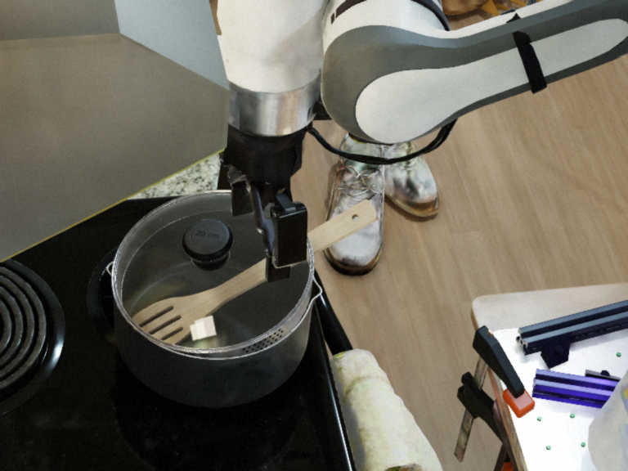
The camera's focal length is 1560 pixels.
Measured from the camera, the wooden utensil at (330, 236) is 1.6 m away.
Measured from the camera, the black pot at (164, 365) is 1.5 m away.
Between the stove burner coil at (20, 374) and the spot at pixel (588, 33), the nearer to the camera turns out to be the spot at pixel (588, 33).
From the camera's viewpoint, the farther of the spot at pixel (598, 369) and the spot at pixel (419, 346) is the spot at pixel (419, 346).
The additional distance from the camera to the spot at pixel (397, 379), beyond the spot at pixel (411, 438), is 1.1 m.
